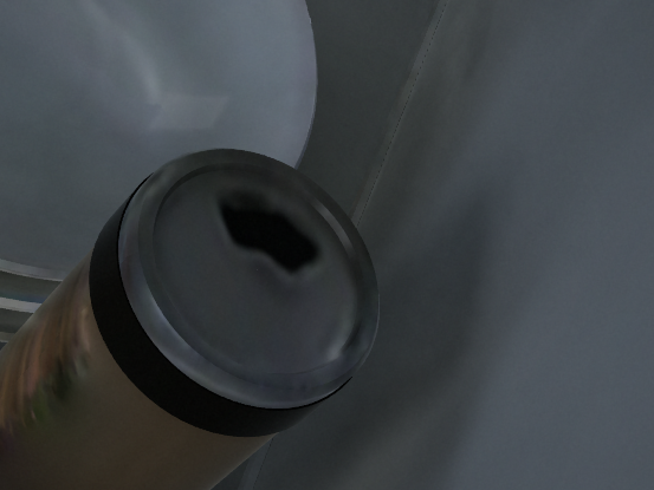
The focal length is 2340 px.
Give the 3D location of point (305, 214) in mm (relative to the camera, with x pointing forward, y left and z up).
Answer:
(482, 4, 6)

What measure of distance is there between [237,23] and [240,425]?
0.167 m

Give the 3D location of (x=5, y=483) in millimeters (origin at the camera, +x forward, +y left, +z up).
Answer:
(511, 70, -52)

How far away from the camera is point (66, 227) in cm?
54.9

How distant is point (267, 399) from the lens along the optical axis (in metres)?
0.456

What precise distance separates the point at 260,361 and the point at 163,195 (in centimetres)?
3.9

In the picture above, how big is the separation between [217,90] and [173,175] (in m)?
0.128

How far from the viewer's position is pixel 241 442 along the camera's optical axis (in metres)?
0.478

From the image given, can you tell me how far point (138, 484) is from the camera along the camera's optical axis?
1.612 ft

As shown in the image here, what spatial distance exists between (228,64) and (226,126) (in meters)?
0.020

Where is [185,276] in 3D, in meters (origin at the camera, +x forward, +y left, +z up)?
(0.459, 0.028, -0.006)

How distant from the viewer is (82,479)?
0.495 m

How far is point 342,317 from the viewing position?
474mm

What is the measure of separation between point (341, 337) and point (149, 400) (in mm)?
41

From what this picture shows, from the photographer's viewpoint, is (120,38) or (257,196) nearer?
(257,196)

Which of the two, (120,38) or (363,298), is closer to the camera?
(363,298)

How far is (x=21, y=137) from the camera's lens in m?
0.566

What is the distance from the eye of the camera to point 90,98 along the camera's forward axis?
1.911ft

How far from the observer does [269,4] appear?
60.6cm

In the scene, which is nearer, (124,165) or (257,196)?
(257,196)
